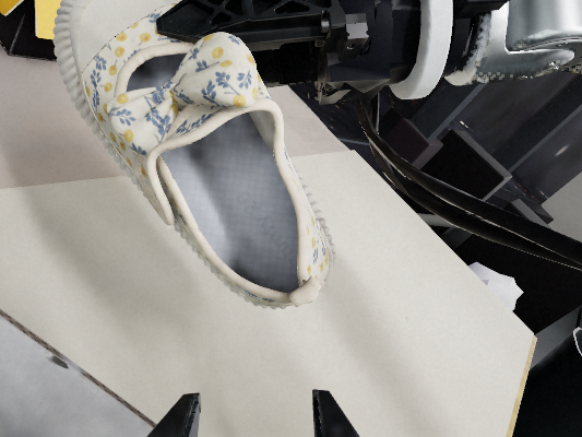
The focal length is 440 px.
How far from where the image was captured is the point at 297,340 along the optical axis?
1.232 feet

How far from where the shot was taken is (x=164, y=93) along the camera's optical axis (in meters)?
0.17

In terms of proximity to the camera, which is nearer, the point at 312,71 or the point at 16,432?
the point at 16,432

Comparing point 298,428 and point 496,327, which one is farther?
point 496,327

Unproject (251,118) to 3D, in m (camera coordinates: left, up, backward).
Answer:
(0.020, 0.050, -0.223)

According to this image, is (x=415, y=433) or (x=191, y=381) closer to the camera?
(x=191, y=381)

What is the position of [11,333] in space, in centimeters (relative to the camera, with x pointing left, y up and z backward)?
(9.9, -4.1, -15.5)

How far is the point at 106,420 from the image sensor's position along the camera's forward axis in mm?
162

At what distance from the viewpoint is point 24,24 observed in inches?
15.85

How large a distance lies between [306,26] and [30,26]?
0.34 metres

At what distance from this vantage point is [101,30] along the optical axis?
19.2 cm

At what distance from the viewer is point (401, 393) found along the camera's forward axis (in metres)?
0.41

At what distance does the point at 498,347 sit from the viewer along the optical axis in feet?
1.91

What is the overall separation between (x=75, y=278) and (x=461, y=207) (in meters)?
0.25

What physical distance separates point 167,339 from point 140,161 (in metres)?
0.17

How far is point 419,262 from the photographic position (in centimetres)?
62.5

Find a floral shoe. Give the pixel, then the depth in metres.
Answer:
(204, 113), 0.163 metres

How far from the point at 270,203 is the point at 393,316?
1.040ft
